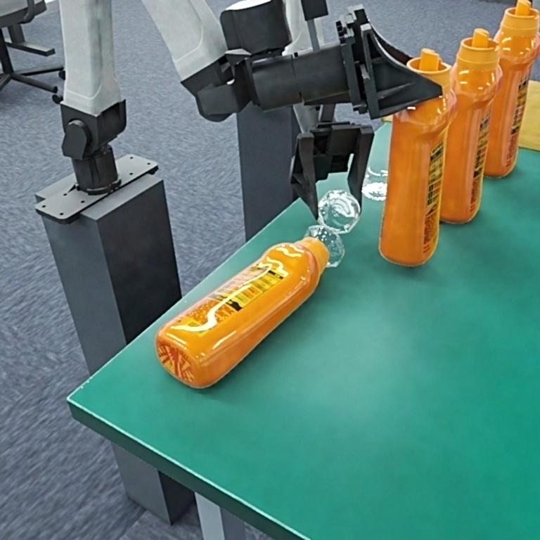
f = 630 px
**Give me the range from the camera to the clear cap @ (337, 211).**
0.926 metres

**I want to know how far the surface at (200, 271) is from the camera.**
2.130 metres

**What is the distance between the camera and the surface at (109, 461)?**
1.534 metres

**What depth does the camera see the surface at (117, 352) at?**
1.089 metres

**I'd like the distance from the camera to the surface at (294, 423).**
0.681 metres

**Give me the range from the camera to the surface at (36, 221).**
2.424 metres

